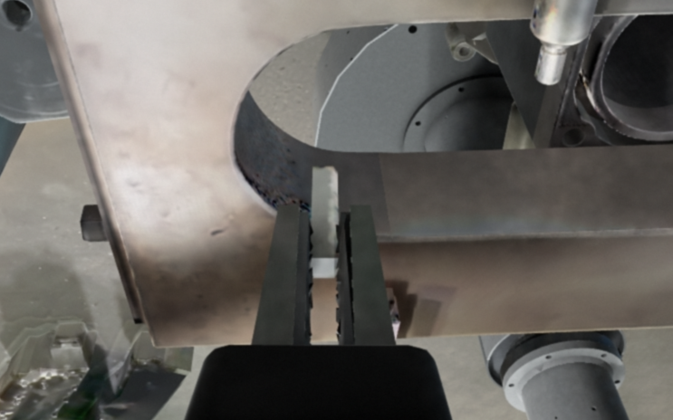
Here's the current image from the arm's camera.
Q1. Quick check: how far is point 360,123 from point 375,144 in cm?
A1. 5.0

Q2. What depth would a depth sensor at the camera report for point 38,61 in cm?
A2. 84.3

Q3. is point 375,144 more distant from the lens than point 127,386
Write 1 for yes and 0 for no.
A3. 0

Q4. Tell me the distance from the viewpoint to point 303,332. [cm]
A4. 11.9

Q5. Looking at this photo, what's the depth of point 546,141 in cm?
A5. 35.5

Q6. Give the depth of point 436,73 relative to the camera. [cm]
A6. 101.8

